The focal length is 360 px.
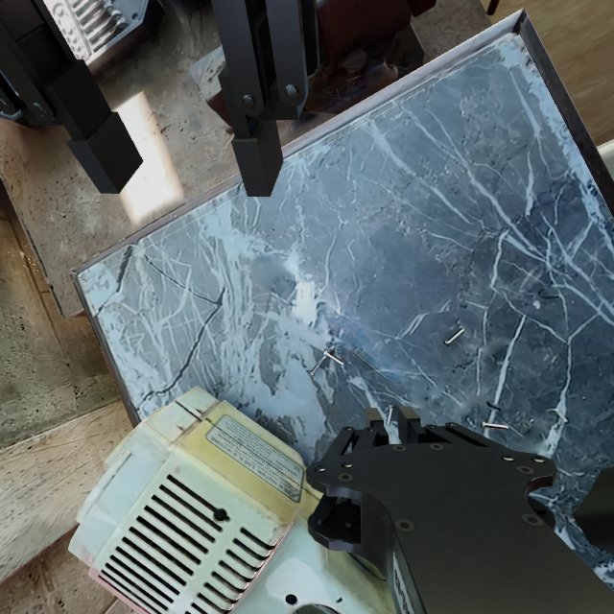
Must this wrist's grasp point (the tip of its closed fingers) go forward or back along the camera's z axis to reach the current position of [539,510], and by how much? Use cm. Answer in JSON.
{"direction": "back", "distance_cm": 6.9}

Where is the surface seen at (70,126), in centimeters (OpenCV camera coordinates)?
(-6.4, -4.9, 9.9)

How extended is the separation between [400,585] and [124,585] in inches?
5.85

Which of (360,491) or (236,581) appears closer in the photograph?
(360,491)

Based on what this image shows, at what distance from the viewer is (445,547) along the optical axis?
9.3 centimetres

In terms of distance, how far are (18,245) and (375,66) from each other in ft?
2.887

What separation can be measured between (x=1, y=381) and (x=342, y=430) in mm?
815

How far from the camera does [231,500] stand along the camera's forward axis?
173 millimetres

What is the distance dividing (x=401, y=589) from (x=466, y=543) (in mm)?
20

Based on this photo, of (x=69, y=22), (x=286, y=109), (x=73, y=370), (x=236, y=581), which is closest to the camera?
(x=286, y=109)

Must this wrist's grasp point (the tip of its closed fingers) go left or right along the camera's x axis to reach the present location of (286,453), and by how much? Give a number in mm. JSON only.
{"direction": "left", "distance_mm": 58}

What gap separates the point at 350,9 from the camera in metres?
0.442

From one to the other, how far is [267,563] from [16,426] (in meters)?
0.748

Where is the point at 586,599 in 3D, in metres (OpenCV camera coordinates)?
(0.059, 0.062, 0.077)

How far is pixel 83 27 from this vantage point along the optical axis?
698 mm

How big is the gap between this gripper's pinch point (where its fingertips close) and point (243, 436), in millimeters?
88

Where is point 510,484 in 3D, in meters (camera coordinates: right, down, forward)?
(0.067, 0.058, 0.119)

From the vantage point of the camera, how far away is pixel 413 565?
8.8 cm

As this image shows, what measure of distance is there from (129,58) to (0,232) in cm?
49.9

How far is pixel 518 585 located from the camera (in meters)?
0.081

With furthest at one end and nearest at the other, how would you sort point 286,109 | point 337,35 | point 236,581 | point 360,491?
point 337,35 > point 236,581 > point 360,491 > point 286,109

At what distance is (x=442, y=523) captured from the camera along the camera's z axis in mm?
102

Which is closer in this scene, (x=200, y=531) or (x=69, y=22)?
(x=200, y=531)

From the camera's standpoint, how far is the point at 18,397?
722 millimetres

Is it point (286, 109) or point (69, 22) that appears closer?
point (286, 109)

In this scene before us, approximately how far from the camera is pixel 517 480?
12.1 cm

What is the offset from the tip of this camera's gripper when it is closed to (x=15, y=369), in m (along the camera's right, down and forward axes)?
(-0.636, 0.065, 0.538)
